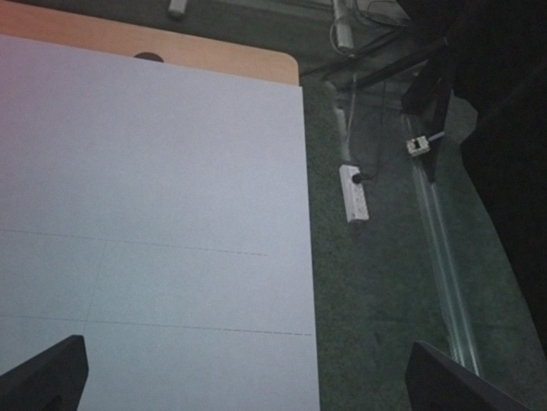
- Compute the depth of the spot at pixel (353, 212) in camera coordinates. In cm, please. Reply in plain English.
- It's about 138.6cm away.
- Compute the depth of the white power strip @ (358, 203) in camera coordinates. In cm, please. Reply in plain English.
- It's about 141.2cm away.
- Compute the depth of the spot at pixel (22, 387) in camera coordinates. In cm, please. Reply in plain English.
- It's about 7.6cm away.
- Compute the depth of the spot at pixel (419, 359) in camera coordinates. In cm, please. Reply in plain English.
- It's about 10.2cm away.
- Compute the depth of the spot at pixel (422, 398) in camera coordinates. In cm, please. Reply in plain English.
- It's about 9.9cm away.
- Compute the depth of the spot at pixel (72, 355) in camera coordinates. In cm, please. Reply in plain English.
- It's about 9.6cm away.
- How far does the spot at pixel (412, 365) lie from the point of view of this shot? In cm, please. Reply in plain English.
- 10.6cm from the camera.
